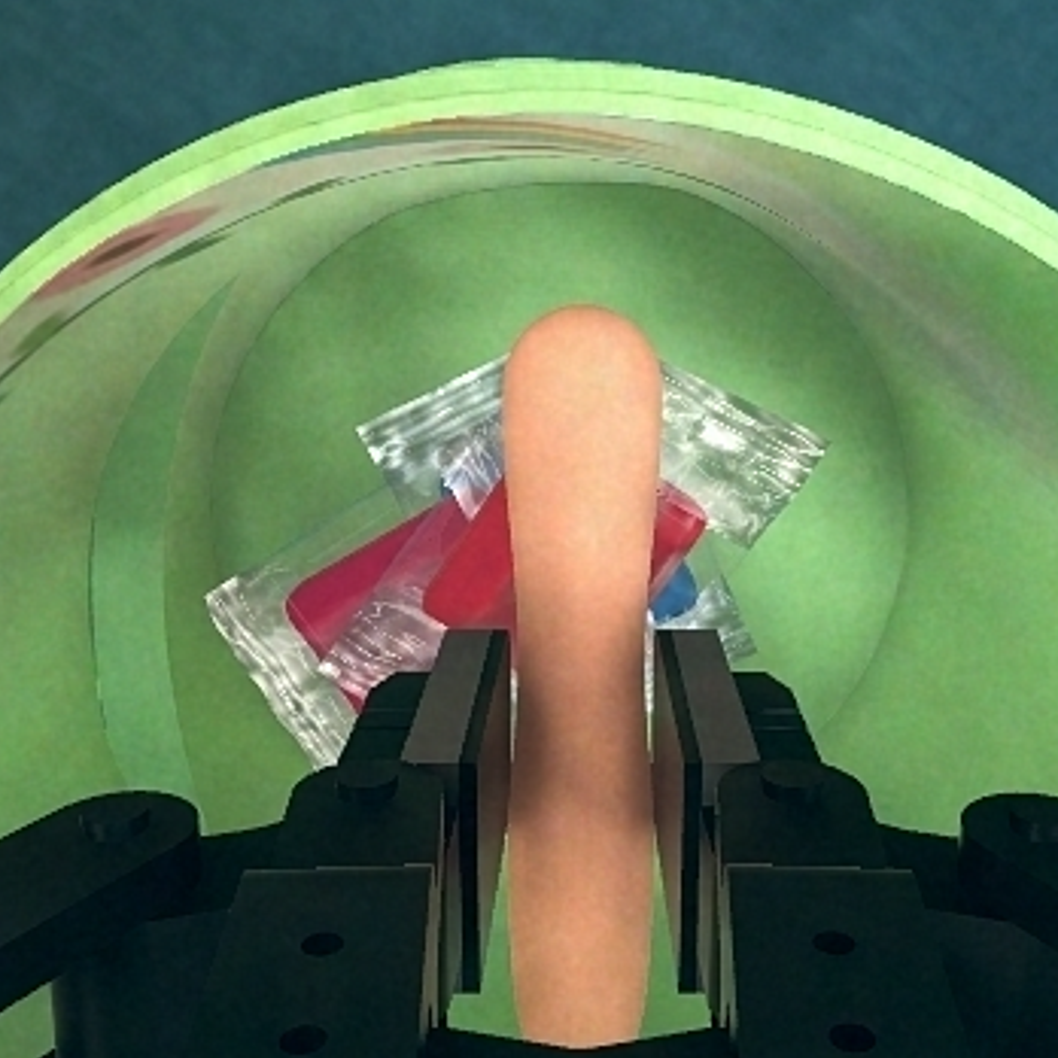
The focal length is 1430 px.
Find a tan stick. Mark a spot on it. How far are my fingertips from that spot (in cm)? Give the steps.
Where the fingertips would meet: pixel (581, 737), depth ≈ 15.3 cm
Tan stick: pixel (563, 895), depth ≈ 15.4 cm
Ahead = object depth - fingertip depth = 15.4 - 15.3 = 0.1 cm
Right of the fingertips ≈ -0.2 cm
Down from the fingertips ≈ 1.7 cm
Straight-line distance = √(ahead² + right² + down²) = √(0.1² + (-0.2)² + 1.7²) = 1.7 cm
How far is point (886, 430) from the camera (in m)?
0.237
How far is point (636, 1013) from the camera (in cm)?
16.1
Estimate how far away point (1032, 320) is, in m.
0.133
